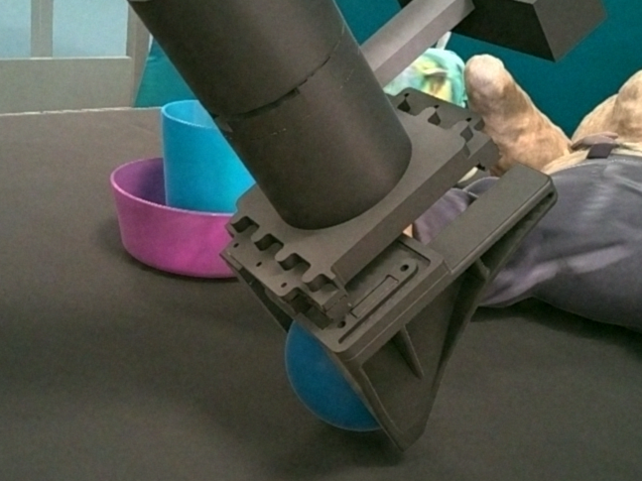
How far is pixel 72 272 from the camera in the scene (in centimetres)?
54.2

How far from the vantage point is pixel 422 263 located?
0.336m

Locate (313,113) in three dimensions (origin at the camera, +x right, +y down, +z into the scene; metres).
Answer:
(-0.003, -0.041, 0.313)

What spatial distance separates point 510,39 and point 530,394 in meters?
0.196

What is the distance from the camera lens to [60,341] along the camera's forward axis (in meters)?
0.459

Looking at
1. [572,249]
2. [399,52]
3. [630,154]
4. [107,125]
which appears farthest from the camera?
[107,125]

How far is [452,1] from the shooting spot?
348mm

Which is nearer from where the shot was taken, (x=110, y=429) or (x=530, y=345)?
(x=110, y=429)

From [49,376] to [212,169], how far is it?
0.550ft

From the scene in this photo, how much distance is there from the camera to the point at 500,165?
0.668 metres

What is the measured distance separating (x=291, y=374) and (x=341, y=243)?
80mm

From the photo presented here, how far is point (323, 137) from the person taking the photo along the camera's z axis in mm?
318

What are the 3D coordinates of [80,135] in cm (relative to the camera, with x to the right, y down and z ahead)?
(-21.0, -9.2, 82.6)

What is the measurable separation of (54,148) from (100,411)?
42.2 centimetres

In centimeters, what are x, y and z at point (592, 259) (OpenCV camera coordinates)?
(14.7, 1.0, 52.1)

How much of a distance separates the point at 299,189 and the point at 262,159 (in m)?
0.017

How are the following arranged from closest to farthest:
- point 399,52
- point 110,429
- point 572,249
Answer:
point 399,52, point 110,429, point 572,249

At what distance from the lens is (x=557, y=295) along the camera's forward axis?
540mm

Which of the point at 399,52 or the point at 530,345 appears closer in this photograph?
the point at 399,52

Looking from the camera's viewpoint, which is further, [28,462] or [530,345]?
[530,345]

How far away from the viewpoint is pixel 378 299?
0.330 m

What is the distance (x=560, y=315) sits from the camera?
1.882 feet

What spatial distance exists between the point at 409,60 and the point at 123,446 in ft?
0.621
